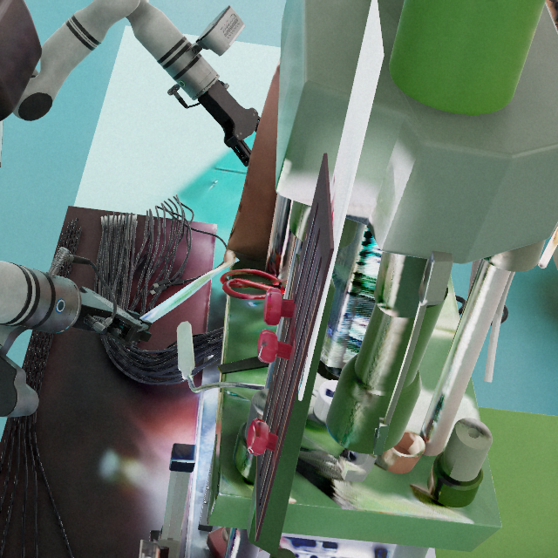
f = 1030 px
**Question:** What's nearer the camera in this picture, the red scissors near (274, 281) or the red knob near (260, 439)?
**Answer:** the red knob

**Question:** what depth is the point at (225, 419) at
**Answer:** ~111.0 cm

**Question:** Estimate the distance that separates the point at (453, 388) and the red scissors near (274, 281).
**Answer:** ~32.0 cm

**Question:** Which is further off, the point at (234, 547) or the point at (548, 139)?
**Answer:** the point at (234, 547)

